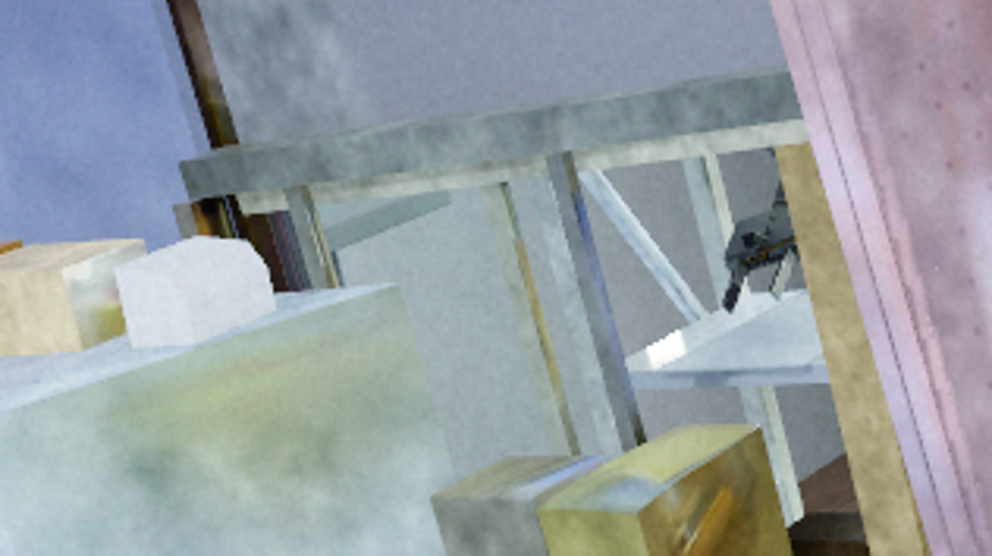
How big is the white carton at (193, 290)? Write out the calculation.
True size ≈ 20.6 cm
Edges: (124, 314), (266, 266)
Size in pixels = √((266 - 124)² + (314 - 266)²) = 150 px
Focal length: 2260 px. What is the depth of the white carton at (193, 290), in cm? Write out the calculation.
Depth = focal length × true size / size in pixels = 2260 × 20.6 / 150 = 310.4 cm
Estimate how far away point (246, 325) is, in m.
3.134
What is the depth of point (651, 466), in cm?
306.1
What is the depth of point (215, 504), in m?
3.090
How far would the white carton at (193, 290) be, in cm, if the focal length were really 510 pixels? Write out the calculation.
Depth = focal length × true size / size in pixels = 510 × 20.6 / 150 = 70.0 cm
